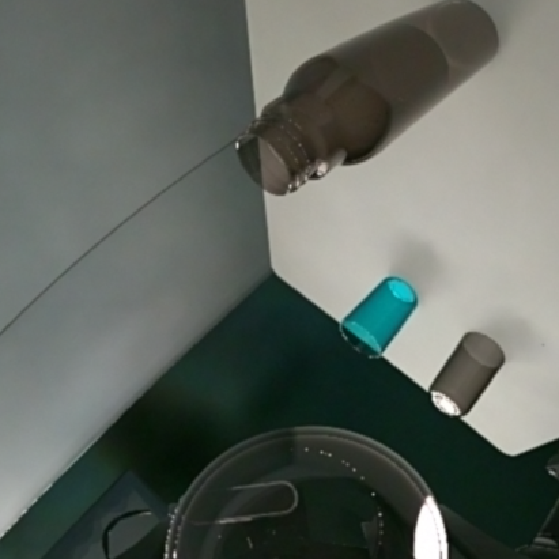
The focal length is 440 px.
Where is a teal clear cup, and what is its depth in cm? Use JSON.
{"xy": [381, 327], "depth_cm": 54.7}
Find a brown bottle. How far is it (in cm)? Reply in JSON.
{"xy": [359, 113], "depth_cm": 18.8}
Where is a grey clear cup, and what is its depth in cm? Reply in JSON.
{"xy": [475, 370], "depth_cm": 51.1}
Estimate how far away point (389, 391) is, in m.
1.885
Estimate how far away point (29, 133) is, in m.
0.439
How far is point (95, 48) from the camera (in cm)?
43.0
